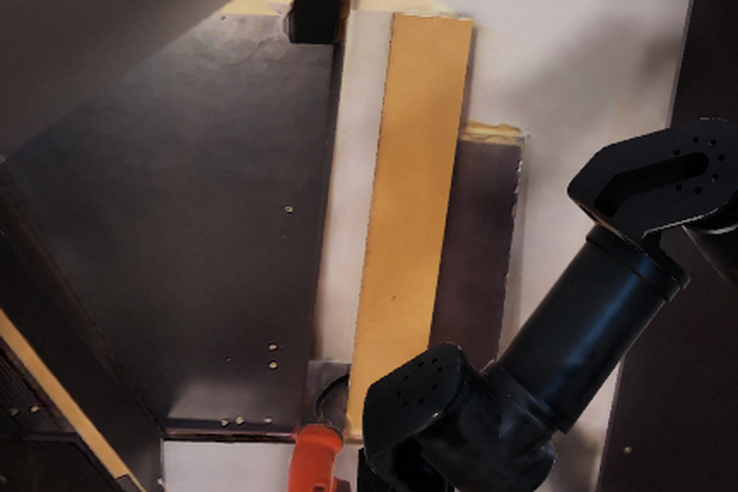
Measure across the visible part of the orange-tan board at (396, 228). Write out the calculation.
Physical size ~ 6.9 cm
Endpoints: (367, 225), (444, 234)
Size in the image = sqrt((444 - 367)**2 + (234 - 225)**2) = 78 px
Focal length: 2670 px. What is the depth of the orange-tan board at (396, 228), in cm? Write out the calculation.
Depth = focal length * physical size / size in the image = 2670 * 6.9 / 78 = 236.2 cm
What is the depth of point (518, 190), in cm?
238.7
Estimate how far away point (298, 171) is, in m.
2.328
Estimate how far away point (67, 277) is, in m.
2.371
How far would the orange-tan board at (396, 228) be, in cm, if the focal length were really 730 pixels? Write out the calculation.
Depth = focal length * physical size / size in the image = 730 * 6.9 / 78 = 64.6 cm
